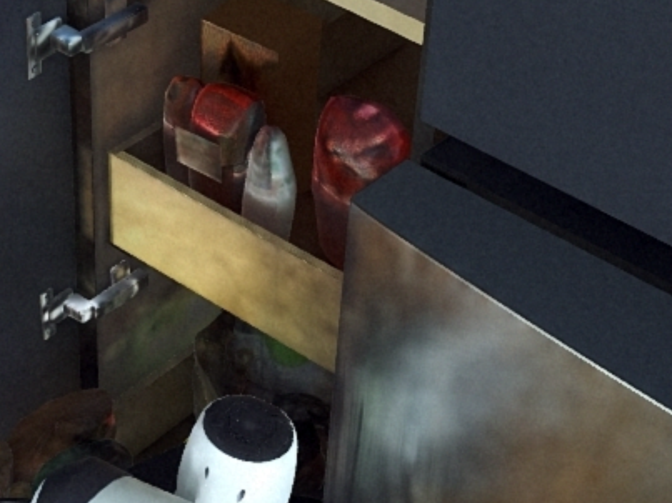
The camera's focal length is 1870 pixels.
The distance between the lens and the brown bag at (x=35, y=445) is 1.7 m.
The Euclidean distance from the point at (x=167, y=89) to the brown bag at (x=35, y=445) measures 0.4 m.
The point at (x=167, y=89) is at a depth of 1.7 m.
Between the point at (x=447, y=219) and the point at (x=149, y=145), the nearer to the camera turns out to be the point at (x=447, y=219).
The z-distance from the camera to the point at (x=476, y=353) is 1.3 m.
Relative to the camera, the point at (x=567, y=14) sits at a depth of 1.2 m.
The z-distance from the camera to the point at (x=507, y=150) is 1.3 m.
